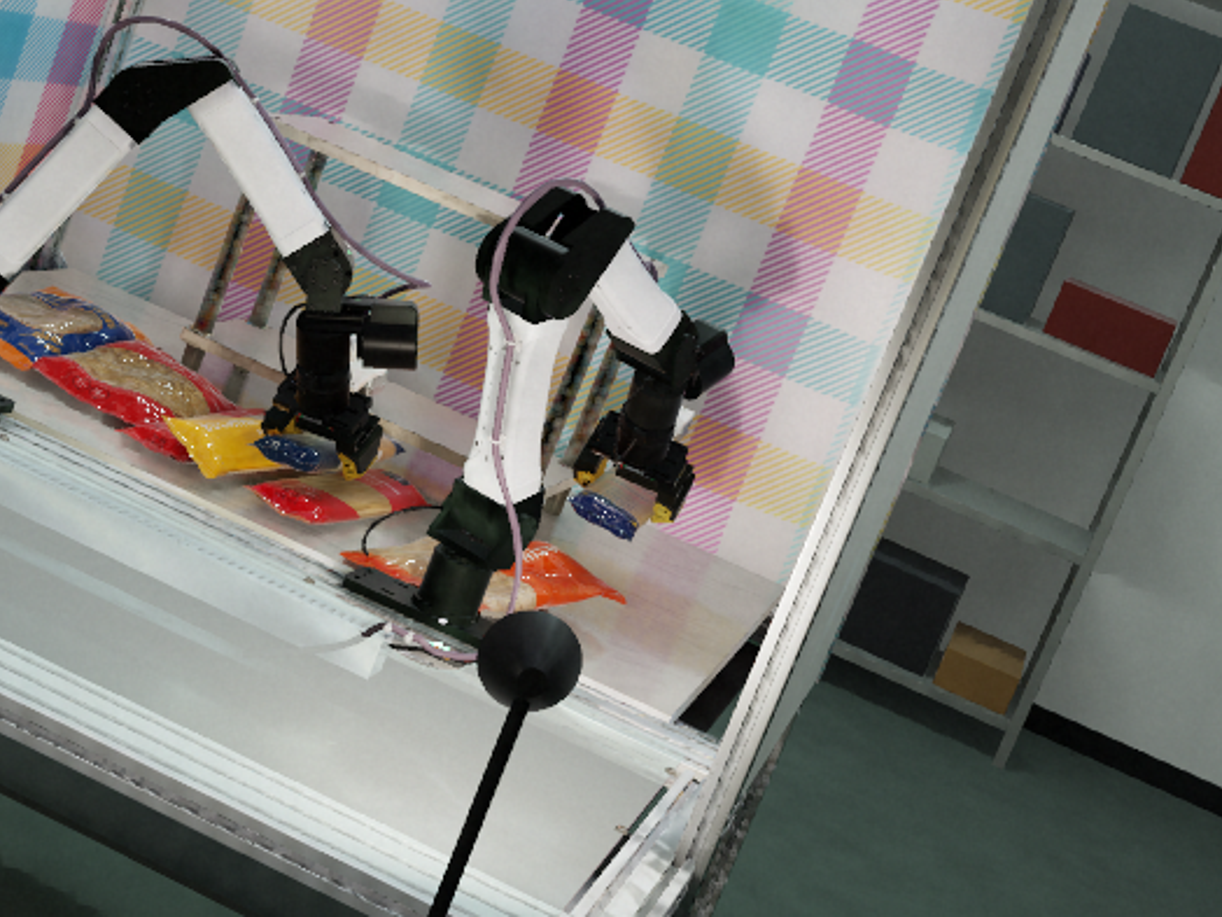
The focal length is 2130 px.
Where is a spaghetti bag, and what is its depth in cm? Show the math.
Location: (292, 451)
Edges: (261, 453), (338, 453)
Apparent span = 338 - 261 = 77 px
True span ≈ 8.2 cm
Distance from the camera = focal length * true span / apparent span = 2130 * 8.2 / 77 = 226.8 cm
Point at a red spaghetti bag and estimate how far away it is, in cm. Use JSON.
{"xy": [332, 502], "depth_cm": 228.3}
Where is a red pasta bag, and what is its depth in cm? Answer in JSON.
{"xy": [145, 369], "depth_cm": 245.5}
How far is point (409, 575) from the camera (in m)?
2.164
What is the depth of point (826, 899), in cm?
391.3
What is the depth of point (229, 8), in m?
2.914
